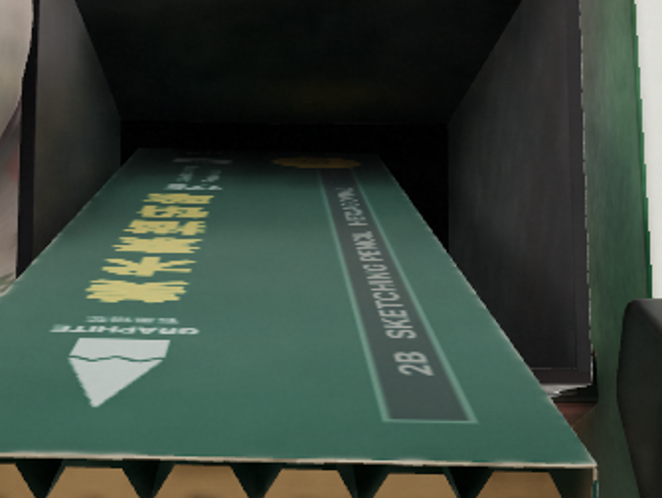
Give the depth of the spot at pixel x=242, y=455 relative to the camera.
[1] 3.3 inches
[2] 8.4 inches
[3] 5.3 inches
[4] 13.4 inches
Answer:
[1] 3.3 inches
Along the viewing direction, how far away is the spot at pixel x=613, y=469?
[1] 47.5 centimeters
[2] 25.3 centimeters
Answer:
[2] 25.3 centimeters
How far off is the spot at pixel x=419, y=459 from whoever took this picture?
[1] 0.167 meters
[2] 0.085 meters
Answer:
[2] 0.085 meters
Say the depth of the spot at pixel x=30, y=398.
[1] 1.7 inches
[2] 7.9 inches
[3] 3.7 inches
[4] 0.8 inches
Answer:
[3] 3.7 inches
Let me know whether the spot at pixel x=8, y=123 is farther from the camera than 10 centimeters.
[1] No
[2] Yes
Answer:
[2] Yes
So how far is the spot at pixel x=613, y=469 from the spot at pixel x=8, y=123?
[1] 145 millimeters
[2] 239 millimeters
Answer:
[1] 145 millimeters
